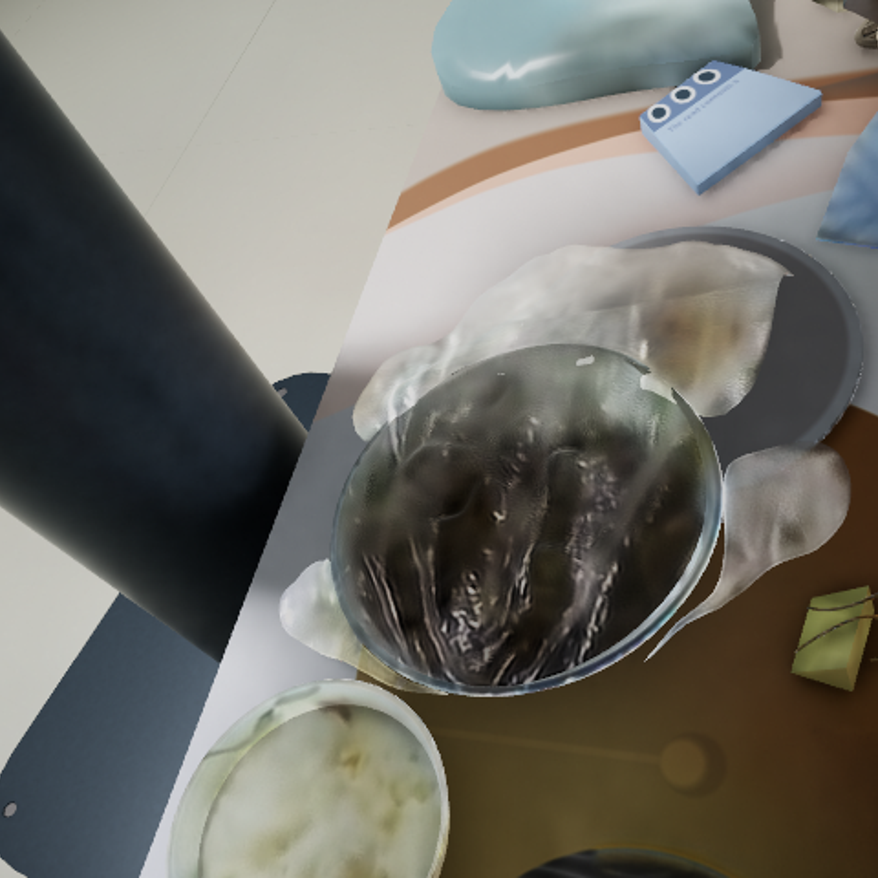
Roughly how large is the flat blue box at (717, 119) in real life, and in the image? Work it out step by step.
Physical span ≈ 9.4 cm
Edges: (664, 159), (775, 77)
Span in the image = √((775 − 664)² + (159 − 77)²) = 138 px
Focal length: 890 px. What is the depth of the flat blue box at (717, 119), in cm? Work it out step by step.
Distance = focal length × physical span / span in the image = 890 × 9.4 / 138 = 60.6 cm
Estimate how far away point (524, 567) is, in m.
0.356
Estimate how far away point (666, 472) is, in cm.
38.0
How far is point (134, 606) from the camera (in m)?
0.855
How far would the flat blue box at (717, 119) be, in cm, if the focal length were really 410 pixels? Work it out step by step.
Distance = focal length × physical span / span in the image = 410 × 9.4 / 138 = 27.9 cm
